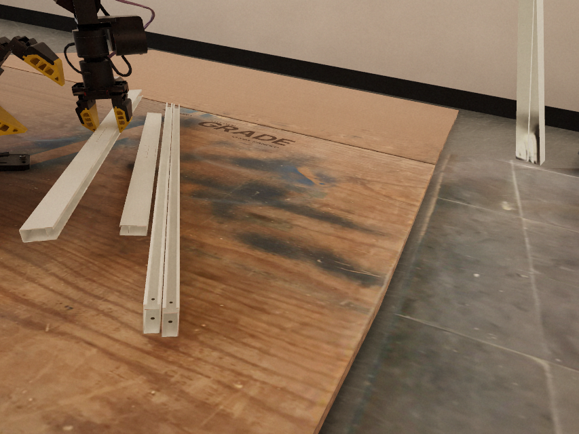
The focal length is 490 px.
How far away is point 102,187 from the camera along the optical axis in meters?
0.935

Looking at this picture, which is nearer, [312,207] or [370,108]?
[312,207]

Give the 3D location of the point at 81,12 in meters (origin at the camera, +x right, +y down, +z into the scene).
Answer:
(-0.369, -0.364, 0.886)

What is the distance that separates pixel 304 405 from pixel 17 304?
354 millimetres

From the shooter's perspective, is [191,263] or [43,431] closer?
[43,431]

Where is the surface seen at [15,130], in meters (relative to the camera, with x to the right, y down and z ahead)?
(-0.426, -0.135, 0.781)

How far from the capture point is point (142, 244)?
75.1 cm

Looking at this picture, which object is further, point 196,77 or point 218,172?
point 196,77

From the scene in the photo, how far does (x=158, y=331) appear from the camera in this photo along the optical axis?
56.6cm

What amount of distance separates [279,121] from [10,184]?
3.080 ft

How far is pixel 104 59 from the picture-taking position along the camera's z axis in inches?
37.81

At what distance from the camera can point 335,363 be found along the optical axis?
550 mm

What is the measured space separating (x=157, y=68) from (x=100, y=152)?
1620 mm

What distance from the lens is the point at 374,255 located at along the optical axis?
31.99 inches

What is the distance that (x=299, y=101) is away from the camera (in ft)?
6.770

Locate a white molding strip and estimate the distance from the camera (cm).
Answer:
(64, 199), 69.7 cm

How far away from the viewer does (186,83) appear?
2084mm

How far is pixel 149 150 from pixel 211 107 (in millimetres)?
638
